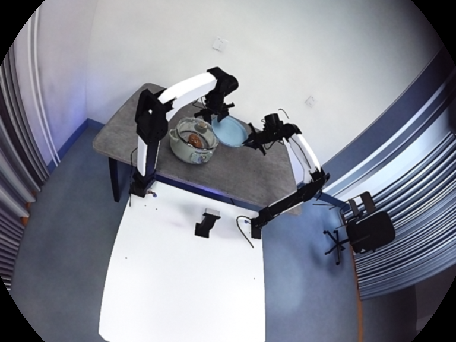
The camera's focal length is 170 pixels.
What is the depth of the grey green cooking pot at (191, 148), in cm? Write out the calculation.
Real size ≈ 23.7 cm
Endpoints: (169, 135), (209, 159)
Apparent size = √((209 - 169)² + (159 - 135)²) = 47 px
Distance from the camera = focal length × real size / apparent size = 170 × 23.7 / 47 = 85.7 cm
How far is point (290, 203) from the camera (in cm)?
67.9
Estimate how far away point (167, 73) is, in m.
1.113
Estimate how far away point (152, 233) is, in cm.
60.7
